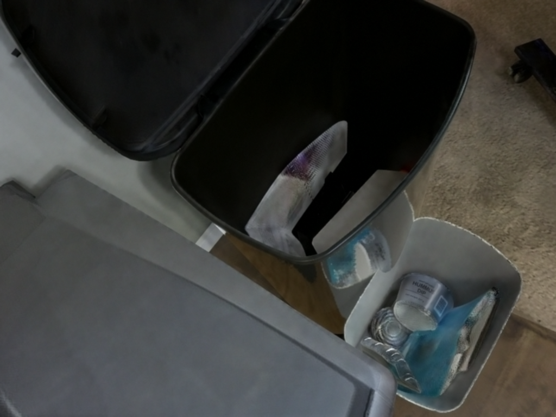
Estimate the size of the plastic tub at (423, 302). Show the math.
Physical size: about 11.8 cm
Edge pixels: (401, 323), (439, 280)
Apparent size = sqrt((439 - 401)^2 + (323 - 280)^2) = 57 px
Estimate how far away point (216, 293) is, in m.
0.463
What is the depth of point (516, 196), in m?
1.133
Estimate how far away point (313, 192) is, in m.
0.970
